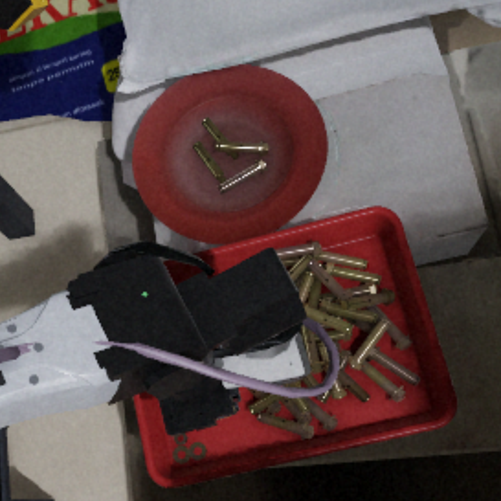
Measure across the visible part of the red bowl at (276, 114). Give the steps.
True size ≈ 21.9 cm
Opposite edges: (134, 173), (326, 136)
Size in the image = √((326 - 134)² + (173 - 136)²) = 196 px
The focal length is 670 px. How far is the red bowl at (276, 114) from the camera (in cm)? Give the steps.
Distance = focal length · true size / size in the image = 670 · 21.9 / 196 = 74.9 cm
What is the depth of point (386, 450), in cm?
68.7
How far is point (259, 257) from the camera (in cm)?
45.0
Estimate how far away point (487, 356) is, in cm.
69.1
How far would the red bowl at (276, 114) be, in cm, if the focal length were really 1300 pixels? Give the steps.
Distance = focal length · true size / size in the image = 1300 · 21.9 / 196 = 145.3 cm
